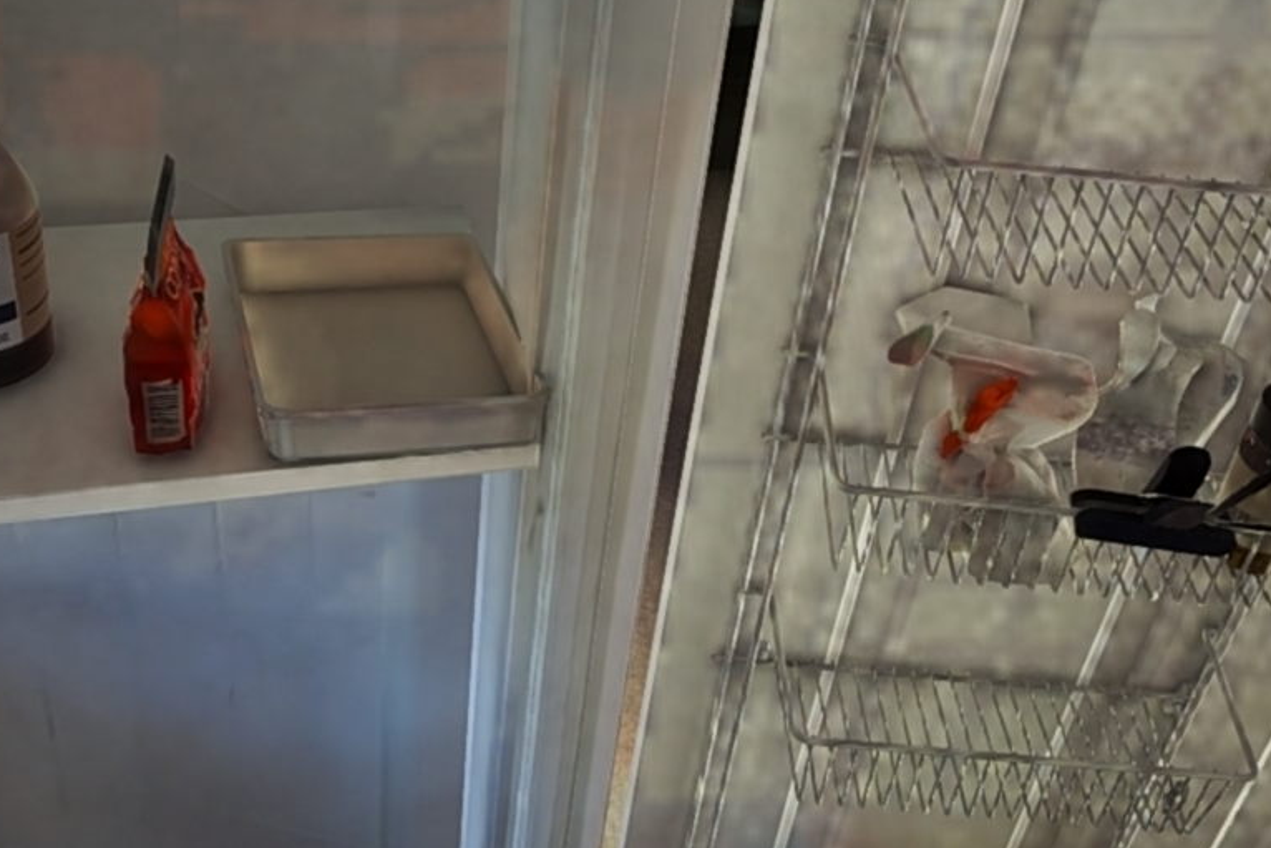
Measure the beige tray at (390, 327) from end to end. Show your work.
Actual size ≈ 17.5 cm
Opposite edges: (244, 351), (519, 334)
Apparent size = √((519 - 244)² + (351 - 334)²) = 276 px
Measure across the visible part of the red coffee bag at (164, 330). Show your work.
Actual size ≈ 15.9 cm
Opposite edges: (157, 190), (171, 452)
Apparent size = √((171 - 157)² + (452 - 190)²) = 262 px
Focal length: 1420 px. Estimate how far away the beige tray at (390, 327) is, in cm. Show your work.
Depth = focal length × actual size / apparent size = 1420 × 17.5 / 276 = 90.0 cm
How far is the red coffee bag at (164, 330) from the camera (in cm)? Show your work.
Depth = focal length × actual size / apparent size = 1420 × 15.9 / 262 = 86.2 cm
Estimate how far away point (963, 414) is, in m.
0.724
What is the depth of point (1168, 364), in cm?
78.0
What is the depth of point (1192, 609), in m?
0.919
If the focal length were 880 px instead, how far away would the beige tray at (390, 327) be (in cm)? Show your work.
Depth = focal length × actual size / apparent size = 880 × 17.5 / 276 = 55.8 cm
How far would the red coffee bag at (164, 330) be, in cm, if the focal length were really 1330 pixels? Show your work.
Depth = focal length × actual size / apparent size = 1330 × 15.9 / 262 = 80.7 cm
